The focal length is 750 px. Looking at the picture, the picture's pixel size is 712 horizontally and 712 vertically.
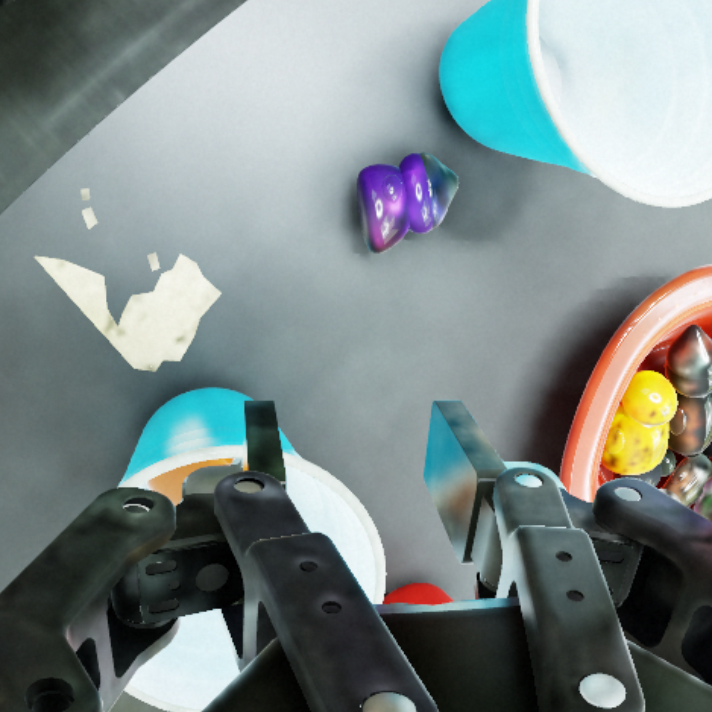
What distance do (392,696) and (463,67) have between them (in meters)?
0.25

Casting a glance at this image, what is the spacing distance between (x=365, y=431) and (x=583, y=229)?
0.14m

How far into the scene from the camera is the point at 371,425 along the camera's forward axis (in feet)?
1.10

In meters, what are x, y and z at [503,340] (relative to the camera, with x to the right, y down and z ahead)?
(0.069, -0.007, 0.344)

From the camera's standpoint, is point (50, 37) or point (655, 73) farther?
point (50, 37)

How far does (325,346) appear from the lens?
12.68 inches

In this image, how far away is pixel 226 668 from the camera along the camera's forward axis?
0.785 feet

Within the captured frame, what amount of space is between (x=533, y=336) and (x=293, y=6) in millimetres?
182

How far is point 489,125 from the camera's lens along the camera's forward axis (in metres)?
0.27

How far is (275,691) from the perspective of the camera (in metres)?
0.08

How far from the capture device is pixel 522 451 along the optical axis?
0.36 meters

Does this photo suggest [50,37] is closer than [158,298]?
No

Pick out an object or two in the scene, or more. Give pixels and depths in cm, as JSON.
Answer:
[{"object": "blue cup", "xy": [644, 96], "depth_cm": 27.0}, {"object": "purple toy", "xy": [412, 190], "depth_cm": 29.3}]

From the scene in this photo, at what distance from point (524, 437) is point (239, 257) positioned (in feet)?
0.54

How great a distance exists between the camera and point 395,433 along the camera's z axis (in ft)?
1.12

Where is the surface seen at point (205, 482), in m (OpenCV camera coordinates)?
(-0.027, 0.023, 0.134)

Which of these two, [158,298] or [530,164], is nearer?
[158,298]

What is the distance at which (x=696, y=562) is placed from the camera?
0.11 metres
